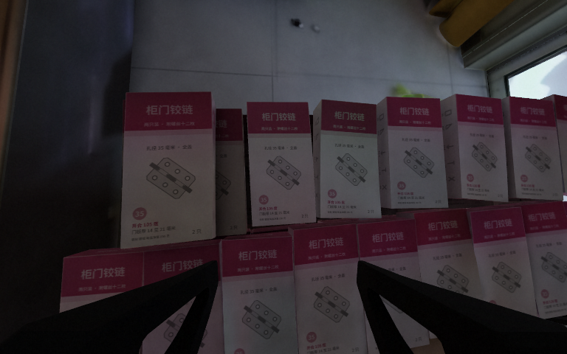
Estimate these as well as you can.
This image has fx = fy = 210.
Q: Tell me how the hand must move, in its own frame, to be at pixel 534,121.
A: right 30.2 cm, up 9.1 cm, forward 16.0 cm
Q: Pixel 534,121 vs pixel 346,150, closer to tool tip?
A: pixel 346,150
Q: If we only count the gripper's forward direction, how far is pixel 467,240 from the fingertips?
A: 10.5 cm
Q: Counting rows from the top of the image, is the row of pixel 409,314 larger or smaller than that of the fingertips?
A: larger
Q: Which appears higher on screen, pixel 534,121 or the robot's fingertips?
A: pixel 534,121
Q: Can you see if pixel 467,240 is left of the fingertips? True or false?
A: false
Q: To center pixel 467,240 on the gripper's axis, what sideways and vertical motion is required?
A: right 19.5 cm, down 3.6 cm
